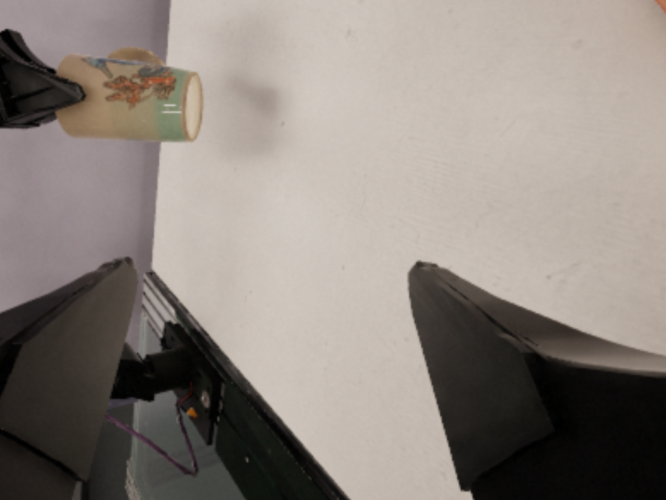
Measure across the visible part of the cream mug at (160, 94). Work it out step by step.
Real size ≈ 12.7 cm
Edges: (85, 94), (203, 94)
Size in the image = 203 − 85 = 118 px
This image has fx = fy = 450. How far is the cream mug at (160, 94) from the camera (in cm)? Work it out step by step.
Distance = focal length × real size / size in the image = 450 × 12.7 / 118 = 48.4 cm
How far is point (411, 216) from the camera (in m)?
0.378
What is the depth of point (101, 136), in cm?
49.7
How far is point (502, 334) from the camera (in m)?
0.090
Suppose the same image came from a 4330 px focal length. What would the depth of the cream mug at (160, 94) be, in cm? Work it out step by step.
Distance = focal length × real size / size in the image = 4330 × 12.7 / 118 = 466.0 cm
